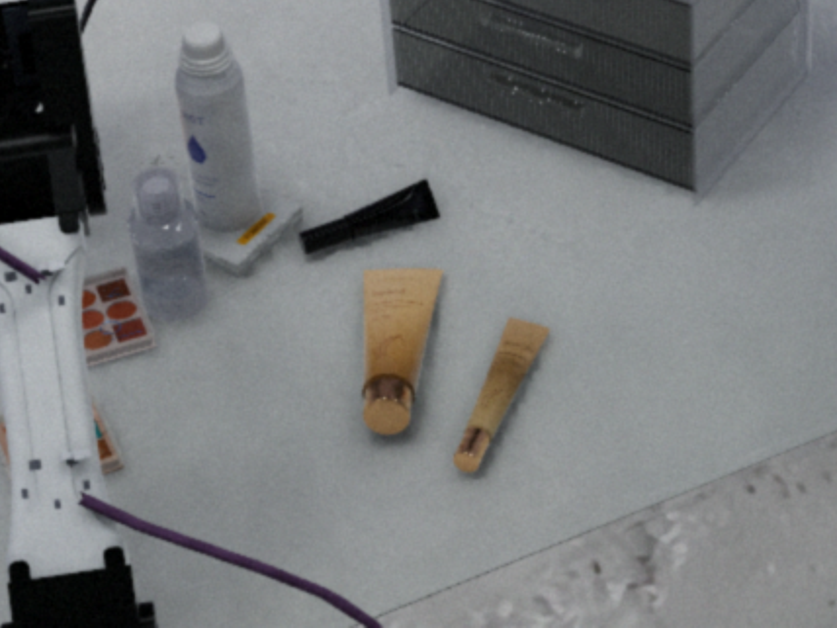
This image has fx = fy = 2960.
**Question:** Any idea how wide the white bottle near (212, 124) is? [meters] Reply in plain English.
**Answer:** The white bottle near (212, 124) has a width of 0.04 m.

**Question:** How much is the distance from the white bottle near (212, 124) to the thin tan cosmetic tube near (505, 368)? [meters] Reply in plain English.
**Answer:** A straight line from the white bottle near (212, 124) to the thin tan cosmetic tube near (505, 368) would be 0.25 m long.

